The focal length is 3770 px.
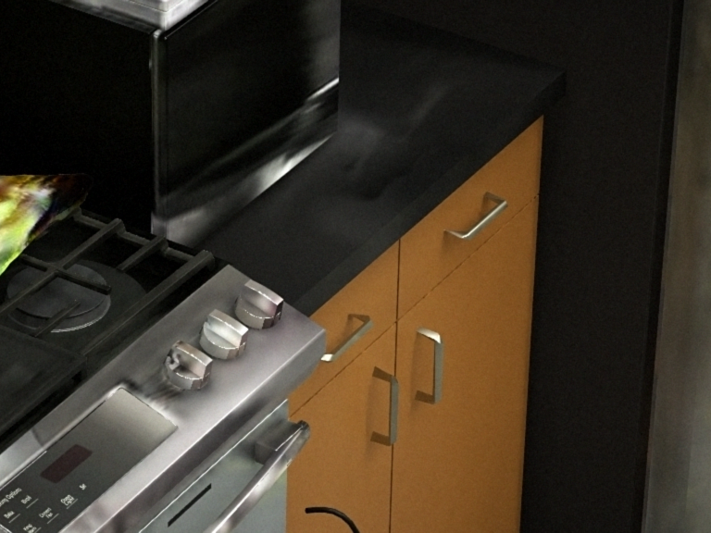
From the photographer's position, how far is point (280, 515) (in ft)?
14.132

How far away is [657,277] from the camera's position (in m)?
4.881

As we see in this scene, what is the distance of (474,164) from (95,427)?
0.820 m

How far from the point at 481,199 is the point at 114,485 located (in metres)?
0.957

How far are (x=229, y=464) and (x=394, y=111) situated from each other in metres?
0.671

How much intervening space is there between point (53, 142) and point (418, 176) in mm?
469

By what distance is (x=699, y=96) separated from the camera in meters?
4.687

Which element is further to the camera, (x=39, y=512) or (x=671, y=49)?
(x=671, y=49)

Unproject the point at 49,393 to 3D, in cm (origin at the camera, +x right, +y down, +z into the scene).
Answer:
(-32.1, 13.4, 395.5)

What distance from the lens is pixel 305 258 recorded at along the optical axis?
4366 mm

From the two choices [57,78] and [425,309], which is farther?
[425,309]

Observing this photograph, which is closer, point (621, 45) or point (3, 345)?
point (3, 345)

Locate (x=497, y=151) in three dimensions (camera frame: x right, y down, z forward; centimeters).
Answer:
(17.5, -14.2, 464.1)

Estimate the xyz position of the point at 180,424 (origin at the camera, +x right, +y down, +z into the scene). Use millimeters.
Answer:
(-185, 167, 3995)

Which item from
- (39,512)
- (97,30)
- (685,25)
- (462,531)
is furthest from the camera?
(462,531)

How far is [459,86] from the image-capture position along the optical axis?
15.436 feet

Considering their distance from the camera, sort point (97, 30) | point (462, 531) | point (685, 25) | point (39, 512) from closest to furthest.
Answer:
point (39, 512) < point (97, 30) < point (685, 25) < point (462, 531)

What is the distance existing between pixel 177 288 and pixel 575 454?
1.014 m

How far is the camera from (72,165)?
14.184ft

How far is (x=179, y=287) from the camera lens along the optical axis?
4.218 m

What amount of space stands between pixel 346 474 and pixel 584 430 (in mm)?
536

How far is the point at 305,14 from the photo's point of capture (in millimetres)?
4421

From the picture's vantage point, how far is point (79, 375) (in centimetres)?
400.4
